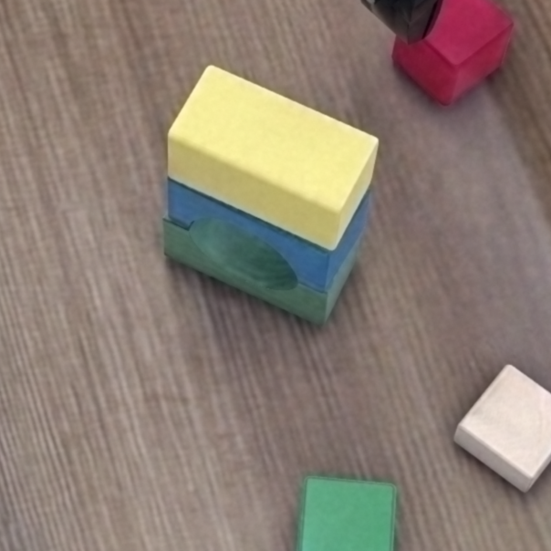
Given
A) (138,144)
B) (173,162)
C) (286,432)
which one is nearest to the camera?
(173,162)

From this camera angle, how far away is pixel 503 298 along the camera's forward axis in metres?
0.659

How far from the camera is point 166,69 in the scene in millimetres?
693

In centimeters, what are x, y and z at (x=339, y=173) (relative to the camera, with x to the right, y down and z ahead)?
(2.0, -3.1, 57.5)

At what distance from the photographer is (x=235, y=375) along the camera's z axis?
643 millimetres

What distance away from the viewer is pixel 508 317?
2.152 ft

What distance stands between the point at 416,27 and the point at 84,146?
13.3 cm

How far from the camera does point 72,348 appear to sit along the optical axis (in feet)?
2.117

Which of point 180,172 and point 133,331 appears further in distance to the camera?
point 133,331

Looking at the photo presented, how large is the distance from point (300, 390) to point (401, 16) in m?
0.131

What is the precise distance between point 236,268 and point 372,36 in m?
0.114

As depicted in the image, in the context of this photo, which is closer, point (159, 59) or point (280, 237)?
point (280, 237)

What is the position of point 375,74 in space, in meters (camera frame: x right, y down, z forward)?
(0.037, -0.074, 0.696)

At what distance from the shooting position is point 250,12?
0.705 metres

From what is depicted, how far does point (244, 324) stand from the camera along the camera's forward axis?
651mm

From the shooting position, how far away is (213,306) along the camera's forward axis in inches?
25.74

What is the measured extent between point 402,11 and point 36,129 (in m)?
0.151
